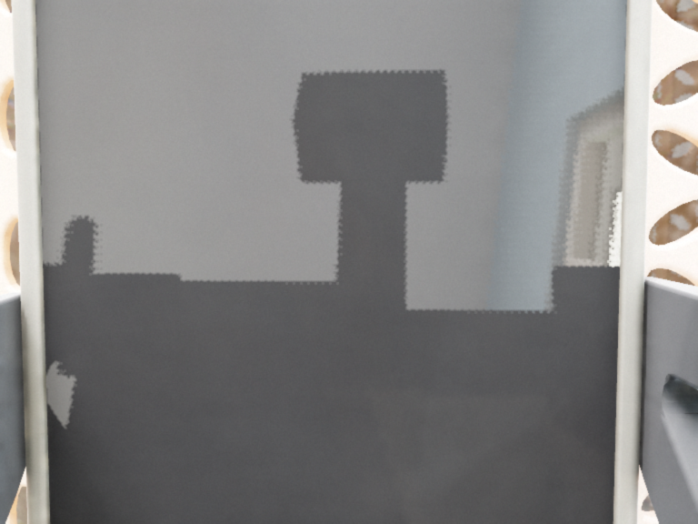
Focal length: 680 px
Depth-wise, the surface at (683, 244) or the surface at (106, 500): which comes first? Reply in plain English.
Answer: The surface at (106, 500).
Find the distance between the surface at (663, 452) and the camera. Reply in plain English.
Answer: About 7.8 cm from the camera.
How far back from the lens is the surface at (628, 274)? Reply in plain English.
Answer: 8.2 cm.
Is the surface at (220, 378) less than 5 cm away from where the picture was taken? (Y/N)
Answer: N
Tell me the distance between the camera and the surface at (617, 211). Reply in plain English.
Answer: The surface at (617, 211) sits about 8.2 cm away.
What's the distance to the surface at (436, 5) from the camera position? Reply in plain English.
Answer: The depth is 8.1 cm.
